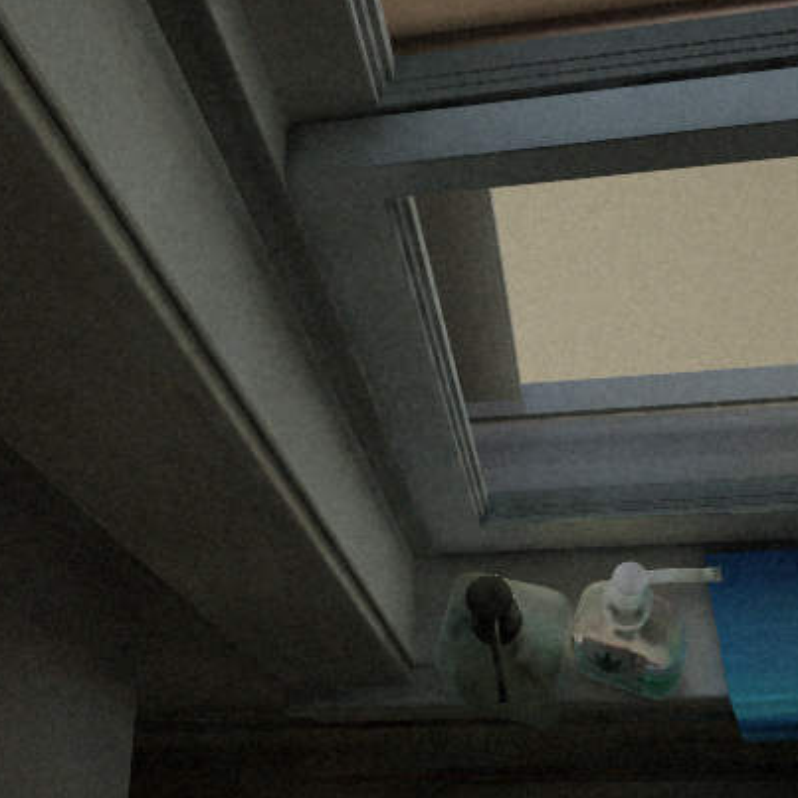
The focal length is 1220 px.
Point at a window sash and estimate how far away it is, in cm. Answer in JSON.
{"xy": [602, 133], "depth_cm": 42.9}
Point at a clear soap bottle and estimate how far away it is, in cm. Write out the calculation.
Location: (628, 662)
Opposite edges: (574, 624), (684, 654)
Apparent size = √((684 − 574)² + (654 − 624)²) = 114 px
True size ≈ 7.0 cm
Depth = focal length × true size / apparent size = 1220 × 7.0 / 114 = 74.9 cm
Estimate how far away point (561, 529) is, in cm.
81.1
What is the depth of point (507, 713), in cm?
77.6
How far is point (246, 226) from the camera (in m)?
0.461
